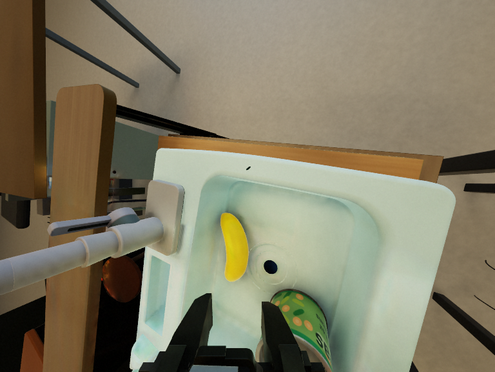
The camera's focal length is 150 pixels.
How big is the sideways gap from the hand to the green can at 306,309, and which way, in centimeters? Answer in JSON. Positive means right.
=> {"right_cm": 7.0}
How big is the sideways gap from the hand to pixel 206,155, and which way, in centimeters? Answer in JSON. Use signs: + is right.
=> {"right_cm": -3.3}
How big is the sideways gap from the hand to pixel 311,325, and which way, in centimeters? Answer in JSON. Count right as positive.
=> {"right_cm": 6.9}
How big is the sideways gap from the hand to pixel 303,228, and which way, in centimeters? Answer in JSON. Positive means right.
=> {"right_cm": 7.5}
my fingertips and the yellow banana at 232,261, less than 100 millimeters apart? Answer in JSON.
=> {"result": true}
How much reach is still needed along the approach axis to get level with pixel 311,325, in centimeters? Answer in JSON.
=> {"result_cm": 1.5}
